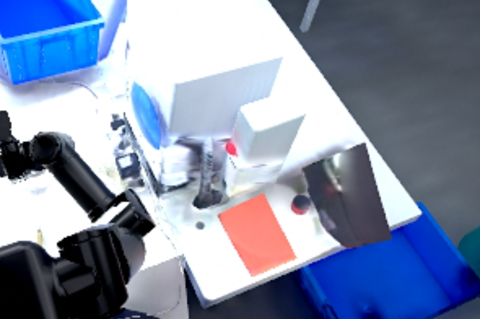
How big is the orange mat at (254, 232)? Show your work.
Real span ≈ 19.8 cm
Edges: (240, 203), (273, 268)
Apparent span = √((273 − 240)² + (268 − 203)²) = 73 px
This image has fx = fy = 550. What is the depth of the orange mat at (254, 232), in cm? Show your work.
Depth = focal length × real span ÷ apparent span = 550 × 19.8 ÷ 73 = 149.2 cm
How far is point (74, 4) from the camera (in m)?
1.776
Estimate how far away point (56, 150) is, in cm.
121.0
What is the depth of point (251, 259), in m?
1.447
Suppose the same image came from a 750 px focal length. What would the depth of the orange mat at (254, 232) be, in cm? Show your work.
Depth = focal length × real span ÷ apparent span = 750 × 19.8 ÷ 73 = 203.4 cm
